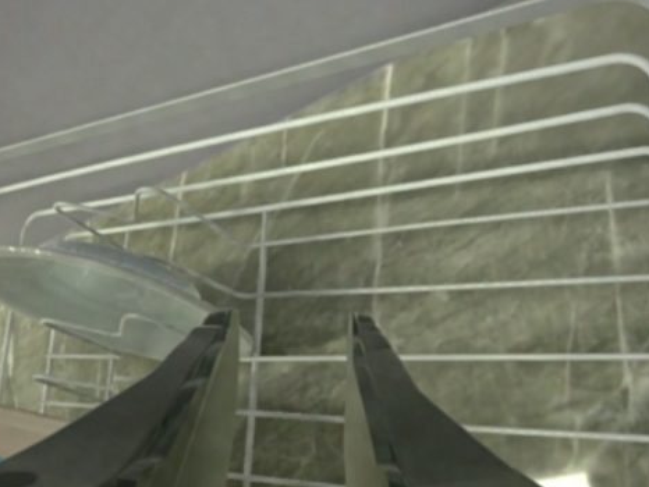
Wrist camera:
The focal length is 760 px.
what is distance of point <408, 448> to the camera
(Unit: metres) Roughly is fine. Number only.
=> 0.09
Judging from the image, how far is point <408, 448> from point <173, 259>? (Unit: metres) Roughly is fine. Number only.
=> 0.39
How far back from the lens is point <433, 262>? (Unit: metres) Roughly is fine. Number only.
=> 0.37
